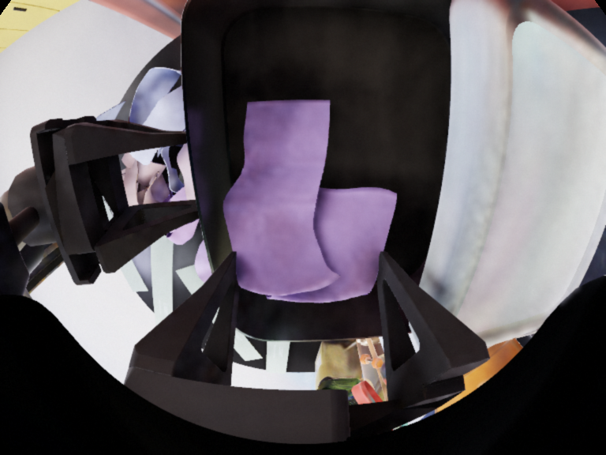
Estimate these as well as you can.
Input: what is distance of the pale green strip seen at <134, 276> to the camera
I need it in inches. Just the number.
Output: 18.3
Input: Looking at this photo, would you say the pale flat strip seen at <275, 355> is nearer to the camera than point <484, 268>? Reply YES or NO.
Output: NO.
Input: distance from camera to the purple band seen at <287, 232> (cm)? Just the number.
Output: 13.4
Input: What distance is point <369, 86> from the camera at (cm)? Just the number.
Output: 14.0
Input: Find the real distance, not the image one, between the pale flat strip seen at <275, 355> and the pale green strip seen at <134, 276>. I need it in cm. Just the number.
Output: 37.0
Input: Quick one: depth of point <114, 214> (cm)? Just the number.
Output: 14.7
